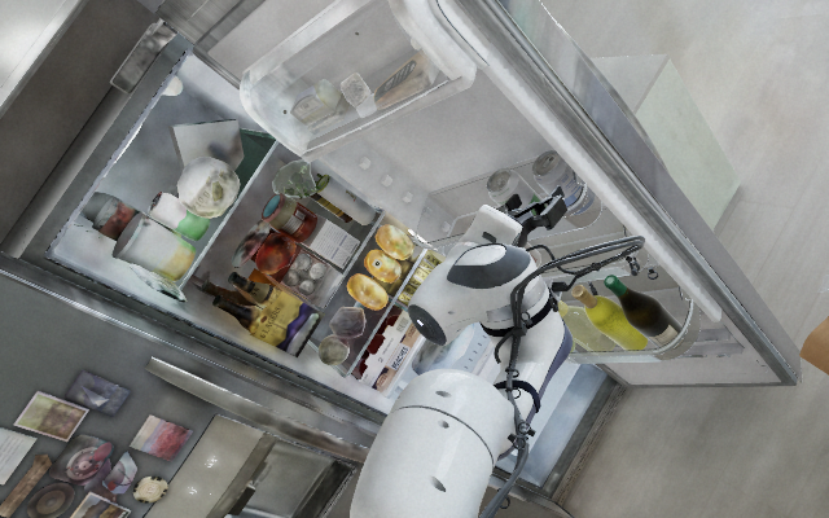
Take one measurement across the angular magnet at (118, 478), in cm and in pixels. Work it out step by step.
Physical span ≈ 7.0 cm
Edges: (110, 491), (133, 460)
Span in the image = √((133 − 110)² + (491 − 460)²) = 39 px
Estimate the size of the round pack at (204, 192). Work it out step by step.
Physical span ≈ 13.1 cm
Edges: (194, 214), (221, 160)
Span in the image = √((221 − 194)² + (214 − 160)²) = 60 px
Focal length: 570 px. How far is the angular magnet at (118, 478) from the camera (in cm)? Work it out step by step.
Depth = focal length × physical span ÷ span in the image = 570 × 7.0 ÷ 39 = 102.3 cm
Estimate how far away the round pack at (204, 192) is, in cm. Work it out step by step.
Depth = focal length × physical span ÷ span in the image = 570 × 13.1 ÷ 60 = 124.5 cm
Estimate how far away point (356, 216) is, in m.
1.447
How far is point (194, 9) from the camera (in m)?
0.908
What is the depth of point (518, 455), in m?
0.530
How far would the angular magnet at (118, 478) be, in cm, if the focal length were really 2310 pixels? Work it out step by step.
Depth = focal length × physical span ÷ span in the image = 2310 × 7.0 ÷ 39 = 414.6 cm
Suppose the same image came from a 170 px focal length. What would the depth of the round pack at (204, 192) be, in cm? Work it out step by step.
Depth = focal length × physical span ÷ span in the image = 170 × 13.1 ÷ 60 = 37.1 cm
